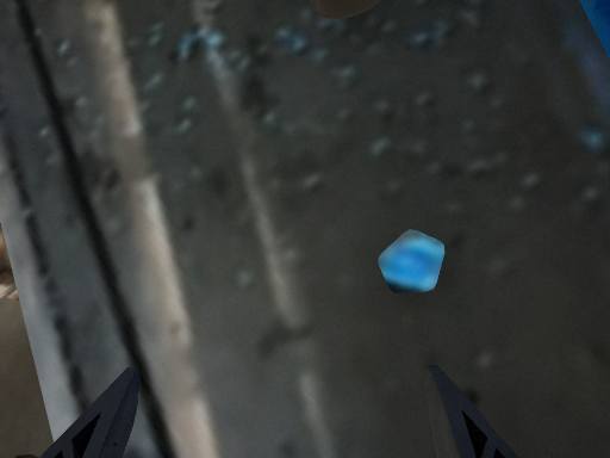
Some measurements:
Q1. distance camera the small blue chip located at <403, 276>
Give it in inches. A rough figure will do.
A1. Somewhere near 7 inches.

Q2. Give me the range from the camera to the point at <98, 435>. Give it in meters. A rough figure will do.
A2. The depth is 0.09 meters.

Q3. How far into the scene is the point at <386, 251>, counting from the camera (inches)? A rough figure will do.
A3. The camera is 7 inches from the point at <386, 251>.

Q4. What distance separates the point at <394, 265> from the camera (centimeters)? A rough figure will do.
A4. Estimated at 18 centimeters.

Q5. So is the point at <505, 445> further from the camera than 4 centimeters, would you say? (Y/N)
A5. Y

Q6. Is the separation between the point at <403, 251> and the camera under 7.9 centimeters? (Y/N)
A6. N

